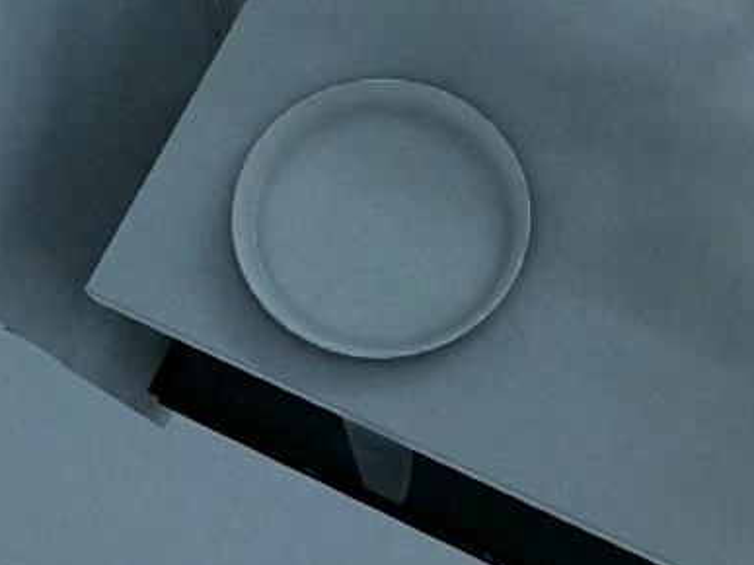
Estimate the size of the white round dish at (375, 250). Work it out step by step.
Actual size ≈ 18.6 cm
Edge pixels: (231, 219), (529, 219)
Apparent size = 529 − 231 = 298 px
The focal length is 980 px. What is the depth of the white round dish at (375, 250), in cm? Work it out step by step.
Depth = focal length × actual size ÷ apparent size = 980 × 18.6 ÷ 298 = 61.2 cm
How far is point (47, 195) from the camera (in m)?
0.837
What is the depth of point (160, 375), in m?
1.297
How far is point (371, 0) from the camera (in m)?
0.677
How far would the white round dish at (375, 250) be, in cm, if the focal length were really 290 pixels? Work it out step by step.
Depth = focal length × actual size ÷ apparent size = 290 × 18.6 ÷ 298 = 18.1 cm
